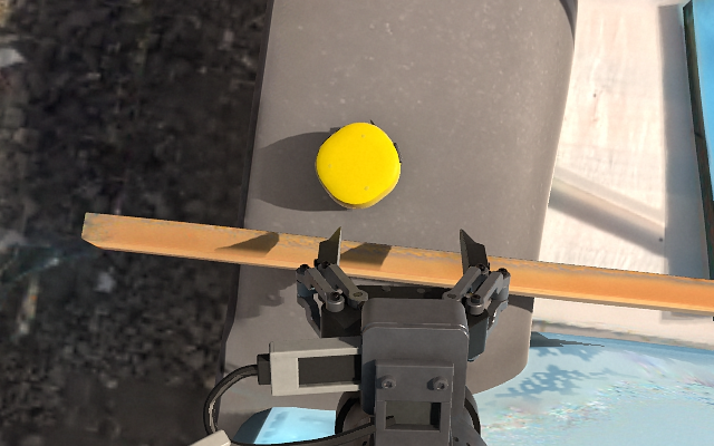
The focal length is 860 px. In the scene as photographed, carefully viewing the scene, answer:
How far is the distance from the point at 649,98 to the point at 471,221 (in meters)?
0.467

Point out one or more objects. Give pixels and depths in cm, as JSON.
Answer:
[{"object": "wooden plank", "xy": [254, 252], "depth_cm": 62.8}]

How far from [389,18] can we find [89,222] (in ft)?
0.934

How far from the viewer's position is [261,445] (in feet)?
1.096

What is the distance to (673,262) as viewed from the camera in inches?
41.10

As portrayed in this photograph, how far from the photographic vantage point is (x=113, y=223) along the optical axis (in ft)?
2.105

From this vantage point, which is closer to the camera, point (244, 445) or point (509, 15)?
point (244, 445)

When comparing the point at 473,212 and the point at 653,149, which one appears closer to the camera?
the point at 473,212

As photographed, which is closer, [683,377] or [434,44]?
[434,44]

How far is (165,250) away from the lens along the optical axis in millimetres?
649

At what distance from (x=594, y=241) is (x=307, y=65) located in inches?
19.53

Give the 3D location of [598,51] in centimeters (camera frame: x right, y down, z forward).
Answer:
(29.6, -21.0, 105.3)

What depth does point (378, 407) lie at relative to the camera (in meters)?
0.336

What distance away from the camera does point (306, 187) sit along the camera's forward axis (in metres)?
0.690

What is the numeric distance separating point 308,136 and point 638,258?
529 millimetres

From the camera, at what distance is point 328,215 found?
0.682m

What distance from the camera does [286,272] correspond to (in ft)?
2.249

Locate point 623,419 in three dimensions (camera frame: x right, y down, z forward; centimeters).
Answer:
(20.2, 14.9, 65.1)
